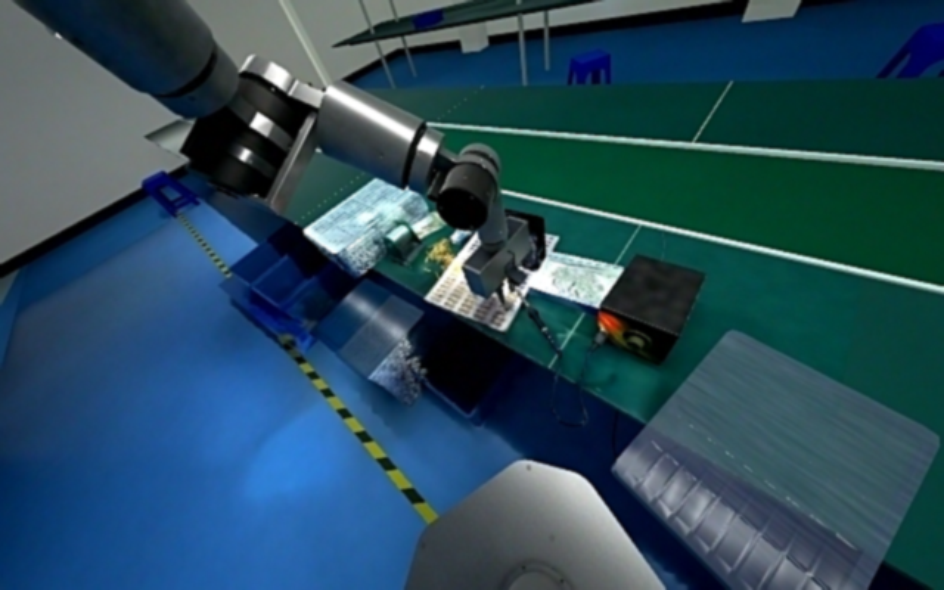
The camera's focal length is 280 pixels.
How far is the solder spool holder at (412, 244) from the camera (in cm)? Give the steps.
Actual size ≈ 11.9 cm
Edges: (386, 253), (424, 248)
Size in the image = √((424 − 386)² + (253 − 248)²) = 38 px
Depth = focal length × actual size ÷ size in the image = 280 × 11.9 ÷ 38 = 87.7 cm
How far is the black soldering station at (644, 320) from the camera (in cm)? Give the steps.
Actual size ≈ 18.5 cm
Edges: (635, 355), (660, 261)
Size in the image = √((660 − 635)² + (355 − 261)²) = 97 px
Depth = focal length × actual size ÷ size in the image = 280 × 18.5 ÷ 97 = 53.4 cm
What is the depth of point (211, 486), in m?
1.411
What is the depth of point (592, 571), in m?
0.666
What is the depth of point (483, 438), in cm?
124.4
